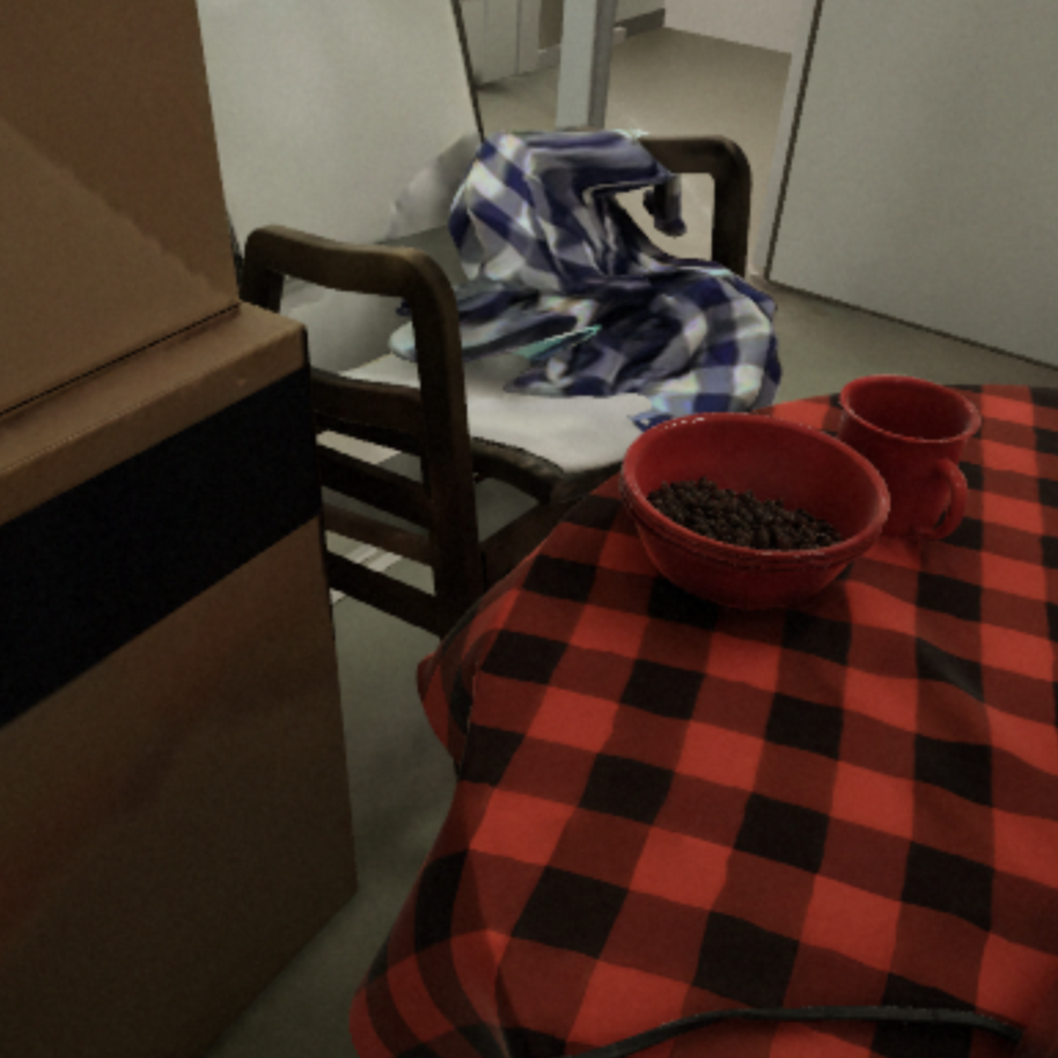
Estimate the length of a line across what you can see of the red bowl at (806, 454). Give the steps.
Real size ≈ 16.2 cm
Opposite edges: (624, 453), (885, 519)
Size in pixels = √((885 − 624)² + (519 − 453)²) = 269 px
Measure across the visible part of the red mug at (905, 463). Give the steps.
Real size ≈ 11.5 cm
Opposite edges: (900, 538), (912, 376)
Size in pixels = √((912 − 900)² + (538 − 376)²) = 162 px
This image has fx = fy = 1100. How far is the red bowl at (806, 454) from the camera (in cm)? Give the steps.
Depth = focal length × real size ÷ size in pixels = 1100 × 16.2 ÷ 269 = 66.2 cm
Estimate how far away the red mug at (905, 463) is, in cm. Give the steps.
Depth = focal length × real size ÷ size in pixels = 1100 × 11.5 ÷ 162 = 78.1 cm
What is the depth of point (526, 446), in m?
1.093
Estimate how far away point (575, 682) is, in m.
0.623
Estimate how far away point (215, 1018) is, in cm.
121.5
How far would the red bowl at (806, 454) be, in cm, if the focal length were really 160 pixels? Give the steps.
Depth = focal length × real size ÷ size in pixels = 160 × 16.2 ÷ 269 = 9.6 cm
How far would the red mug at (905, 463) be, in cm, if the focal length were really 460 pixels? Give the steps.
Depth = focal length × real size ÷ size in pixels = 460 × 11.5 ÷ 162 = 32.7 cm
